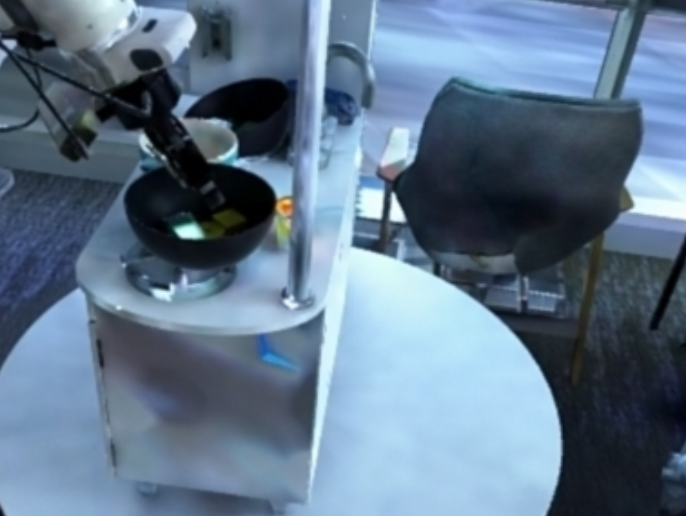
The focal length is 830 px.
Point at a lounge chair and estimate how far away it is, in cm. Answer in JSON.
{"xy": [512, 206], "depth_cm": 232.6}
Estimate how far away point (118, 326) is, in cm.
104.2
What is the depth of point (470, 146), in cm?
213.6
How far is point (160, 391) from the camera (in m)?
1.106
